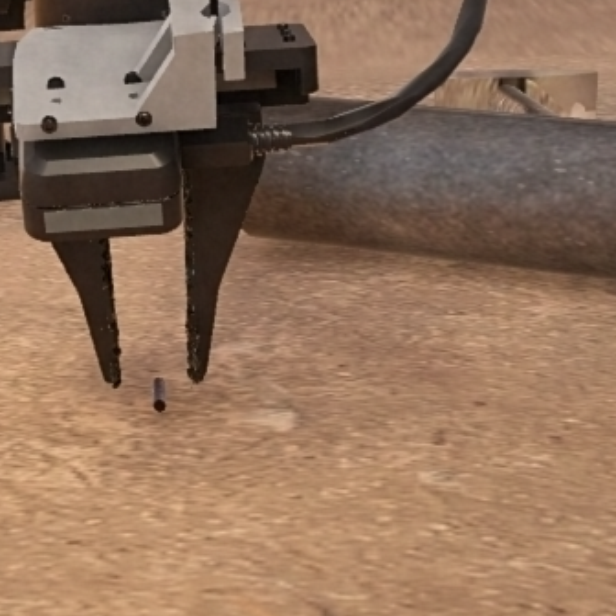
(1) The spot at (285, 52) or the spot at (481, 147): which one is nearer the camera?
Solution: spot at (285, 52)
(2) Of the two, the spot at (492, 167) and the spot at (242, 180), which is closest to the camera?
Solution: spot at (242, 180)
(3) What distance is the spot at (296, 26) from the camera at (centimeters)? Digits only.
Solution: 70.7
